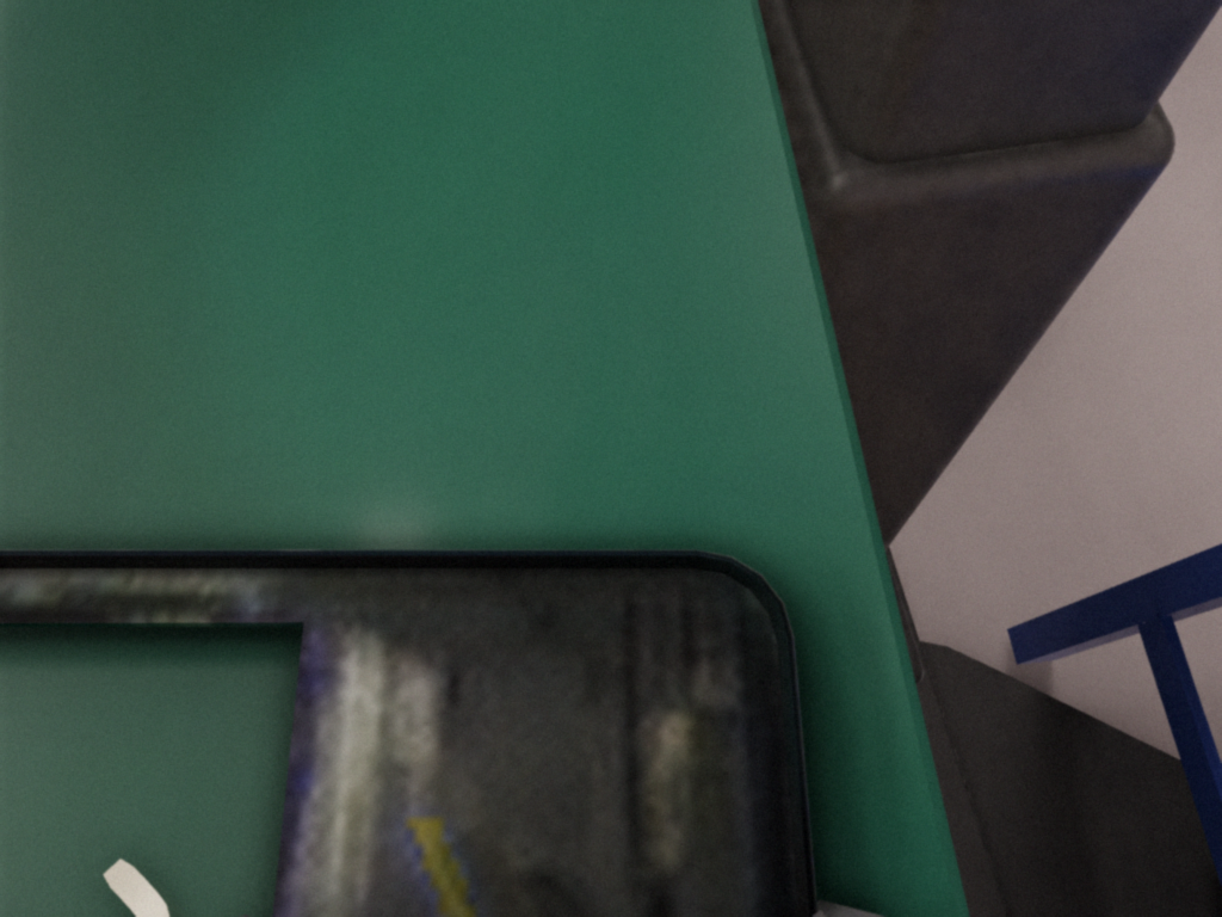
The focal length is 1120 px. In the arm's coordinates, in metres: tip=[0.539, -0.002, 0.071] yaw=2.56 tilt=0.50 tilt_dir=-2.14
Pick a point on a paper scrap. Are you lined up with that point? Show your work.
Paper scrap: pixel (128, 874)
Spot straight below the gripper: below the picture
Offset right in the picture ~ -0.045 m
Offset up in the picture ~ 0.009 m
Picture right, in the arm's axes = (cos(yaw), sin(yaw)) = (cos(2.56), sin(2.56)) = (-0.836, 0.549)
Picture up, in the arm's axes = (-sin(yaw), cos(yaw)) = (-0.549, -0.836)
Move = offset right * picture right + offset up * picture up = -0.045 * (-0.836, 0.549) + 0.009 * (-0.549, -0.836) = (0.033, -0.032) m
Target = tip + move = (0.539, -0.002) + (0.033, -0.032) = (0.572, -0.034) m
Length of the move = sqrt(0.033**2 + (-0.032)**2) = 0.046 m
Lined up (within 0.02 m)? 0.046 >= 0.02, so no
